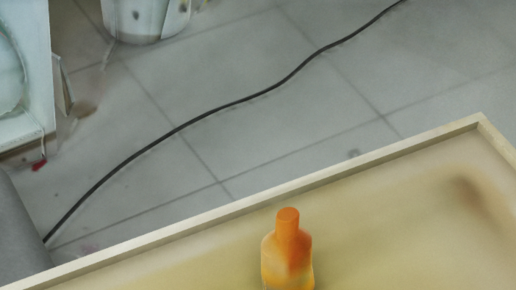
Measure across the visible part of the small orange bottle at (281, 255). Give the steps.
True span ≈ 2.5 cm
Opposite edges: (261, 257), (312, 253)
Span in the image = sqrt((312 - 261)^2 + (257 - 253)^2) = 51 px
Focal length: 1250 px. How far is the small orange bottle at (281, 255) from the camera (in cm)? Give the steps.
Depth = focal length * true span / span in the image = 1250 * 2.5 / 51 = 61.3 cm
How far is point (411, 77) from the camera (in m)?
2.07
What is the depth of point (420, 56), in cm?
210.8
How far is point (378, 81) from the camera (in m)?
2.06
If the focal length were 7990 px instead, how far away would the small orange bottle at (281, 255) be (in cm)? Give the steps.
Depth = focal length * true span / span in the image = 7990 * 2.5 / 51 = 391.7 cm
